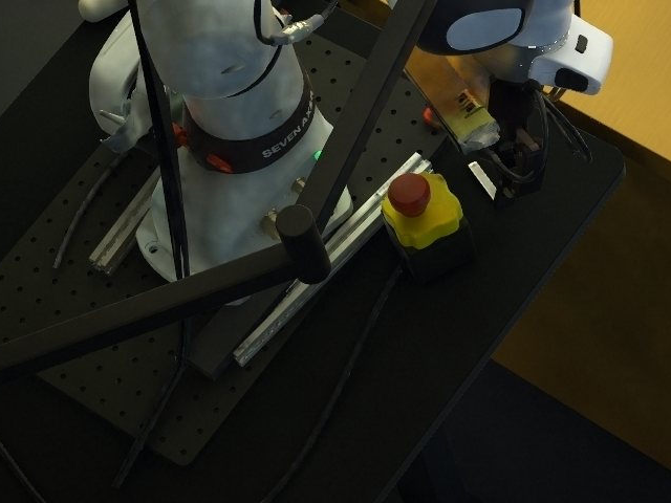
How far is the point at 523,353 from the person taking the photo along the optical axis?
3.096 m

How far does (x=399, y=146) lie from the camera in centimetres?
221.2

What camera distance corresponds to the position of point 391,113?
223.7 centimetres

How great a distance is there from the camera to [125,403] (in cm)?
212.4

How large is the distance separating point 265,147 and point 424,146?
21.8cm

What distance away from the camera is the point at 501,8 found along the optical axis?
1.894m

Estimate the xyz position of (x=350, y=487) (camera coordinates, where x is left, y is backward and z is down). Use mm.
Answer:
(-14, -2047, 216)

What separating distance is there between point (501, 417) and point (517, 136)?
1.137 meters

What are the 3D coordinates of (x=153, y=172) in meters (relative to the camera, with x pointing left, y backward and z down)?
(0.181, -2.227, -0.079)

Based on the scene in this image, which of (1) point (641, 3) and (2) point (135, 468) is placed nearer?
(2) point (135, 468)

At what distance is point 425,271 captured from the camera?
2.120 meters

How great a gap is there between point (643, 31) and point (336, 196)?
86.0 cm

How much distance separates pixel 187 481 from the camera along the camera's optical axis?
6.831ft

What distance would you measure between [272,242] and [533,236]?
25.0 centimetres

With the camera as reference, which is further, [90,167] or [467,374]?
[90,167]

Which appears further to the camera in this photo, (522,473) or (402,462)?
(522,473)

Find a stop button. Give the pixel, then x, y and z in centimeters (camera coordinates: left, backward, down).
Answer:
[411, 206], at (-6.9, -205.0, -4.1)

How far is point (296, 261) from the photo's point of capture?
1.454m
